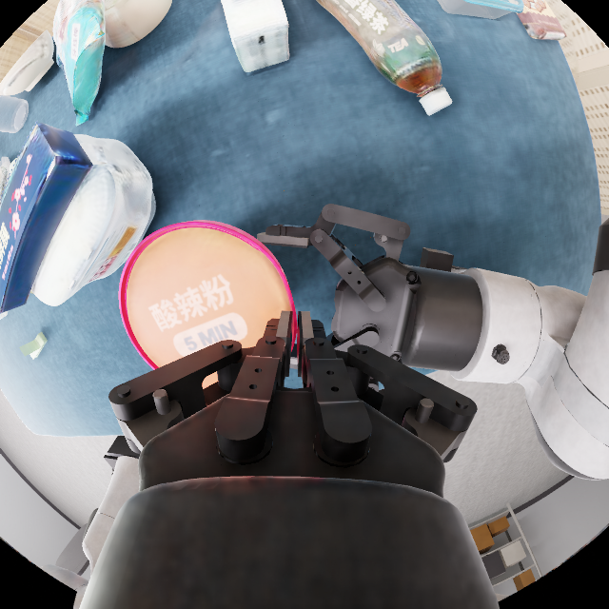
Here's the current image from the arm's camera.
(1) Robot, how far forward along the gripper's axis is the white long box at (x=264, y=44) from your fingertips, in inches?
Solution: 3.3
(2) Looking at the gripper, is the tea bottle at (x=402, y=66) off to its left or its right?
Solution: right
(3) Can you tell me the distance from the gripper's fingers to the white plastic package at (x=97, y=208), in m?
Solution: 0.169
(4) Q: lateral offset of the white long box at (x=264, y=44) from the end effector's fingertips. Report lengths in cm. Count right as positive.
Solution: -2.8
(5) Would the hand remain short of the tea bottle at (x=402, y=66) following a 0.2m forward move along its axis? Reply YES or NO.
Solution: NO
